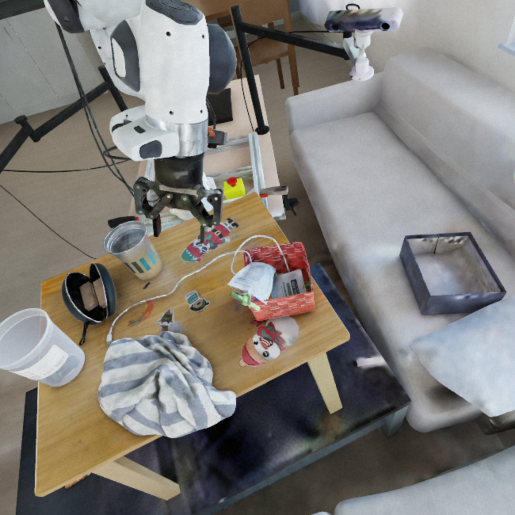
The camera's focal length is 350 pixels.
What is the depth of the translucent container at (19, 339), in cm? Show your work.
Actual span ≈ 12.1 cm
Opposite edges: (26, 377), (47, 313)
Apparent span = √((47 - 26)² + (377 - 313)²) = 67 px
Depth = focal length · actual span / apparent span = 350 · 12.1 / 67 = 63.2 cm
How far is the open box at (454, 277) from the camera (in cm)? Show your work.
Actual span ≈ 32.9 cm
Opposite edges: (438, 233), (467, 312)
Apparent span = √((467 - 438)² + (312 - 233)²) = 84 px
Depth = focal length · actual span / apparent span = 350 · 32.9 / 84 = 137.1 cm
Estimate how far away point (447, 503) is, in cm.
90.2
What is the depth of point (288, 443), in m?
1.057
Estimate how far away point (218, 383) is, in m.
0.660
